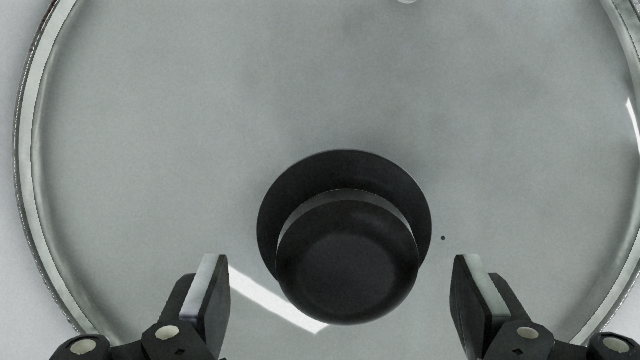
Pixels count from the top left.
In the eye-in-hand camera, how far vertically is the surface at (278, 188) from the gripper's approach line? 1.0 inches up
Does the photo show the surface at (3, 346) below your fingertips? Yes
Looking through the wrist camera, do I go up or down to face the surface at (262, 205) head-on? Up
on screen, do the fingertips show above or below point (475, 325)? Above
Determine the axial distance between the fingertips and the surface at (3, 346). Around 1.7 inches
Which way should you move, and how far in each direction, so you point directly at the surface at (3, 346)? 5.8 inches left; 2.5 inches down
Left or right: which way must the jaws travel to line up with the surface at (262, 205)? Left
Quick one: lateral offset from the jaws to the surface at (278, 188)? 0.8 inches left
